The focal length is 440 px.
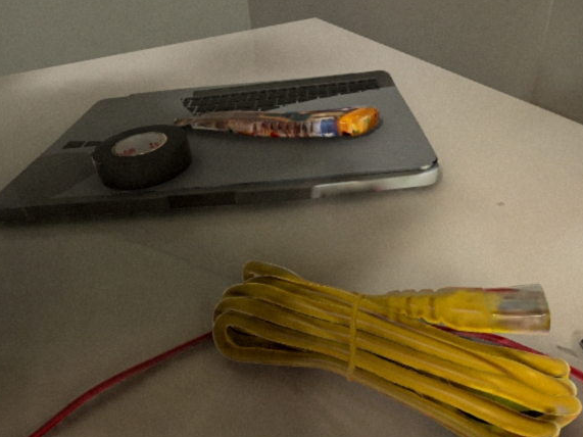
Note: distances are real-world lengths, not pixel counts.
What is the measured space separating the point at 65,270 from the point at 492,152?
289mm

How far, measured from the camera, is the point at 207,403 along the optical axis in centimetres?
17.0

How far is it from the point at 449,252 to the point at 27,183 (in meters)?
0.292

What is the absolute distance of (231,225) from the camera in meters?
0.271

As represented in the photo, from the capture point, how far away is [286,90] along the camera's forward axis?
429 mm

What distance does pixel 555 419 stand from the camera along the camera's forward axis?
0.144 metres

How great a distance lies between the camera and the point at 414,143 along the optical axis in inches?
11.88

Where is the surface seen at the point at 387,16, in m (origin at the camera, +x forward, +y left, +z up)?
(0.567, -0.120, 0.253)

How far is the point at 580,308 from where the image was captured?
19.5 cm

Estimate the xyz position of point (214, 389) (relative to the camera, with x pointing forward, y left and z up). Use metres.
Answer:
(0.175, 0.031, -0.069)

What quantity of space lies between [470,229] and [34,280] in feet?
0.807

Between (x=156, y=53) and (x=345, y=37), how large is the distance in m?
0.286

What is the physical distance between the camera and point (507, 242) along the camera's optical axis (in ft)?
0.772

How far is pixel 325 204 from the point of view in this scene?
281mm

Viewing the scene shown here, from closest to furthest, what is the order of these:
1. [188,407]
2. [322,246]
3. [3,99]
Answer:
[188,407] → [322,246] → [3,99]

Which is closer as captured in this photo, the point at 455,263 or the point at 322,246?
the point at 455,263

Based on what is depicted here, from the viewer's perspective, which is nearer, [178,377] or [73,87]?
[178,377]

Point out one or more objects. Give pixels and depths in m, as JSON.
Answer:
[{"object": "utility knife", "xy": [318, 125], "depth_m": 0.317}, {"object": "black tape roll", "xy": [130, 163], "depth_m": 0.281}]
